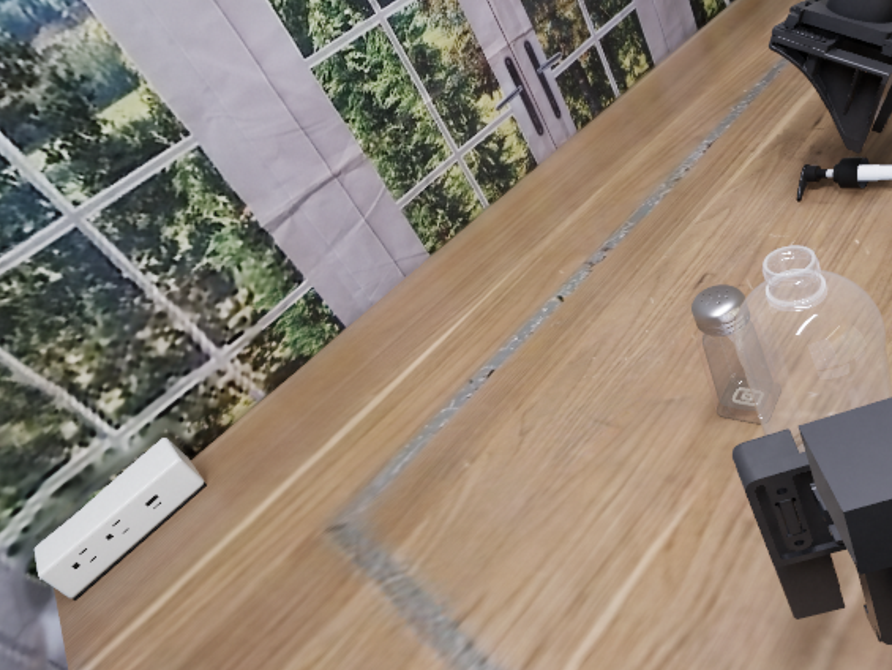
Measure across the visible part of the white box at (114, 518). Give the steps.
Actual size ≈ 6.8 cm
Opposite edges: (95, 496), (138, 546)
Apparent size = √((138 - 95)² + (546 - 496)²) = 66 px
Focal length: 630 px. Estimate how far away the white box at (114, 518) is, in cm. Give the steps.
Depth = focal length · actual size / apparent size = 630 · 6.8 / 66 = 64.9 cm
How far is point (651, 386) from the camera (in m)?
0.504
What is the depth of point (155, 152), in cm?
61.9
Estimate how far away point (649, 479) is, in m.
0.435
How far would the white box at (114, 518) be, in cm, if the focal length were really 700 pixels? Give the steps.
Depth = focal length · actual size / apparent size = 700 · 6.8 / 66 = 72.1 cm
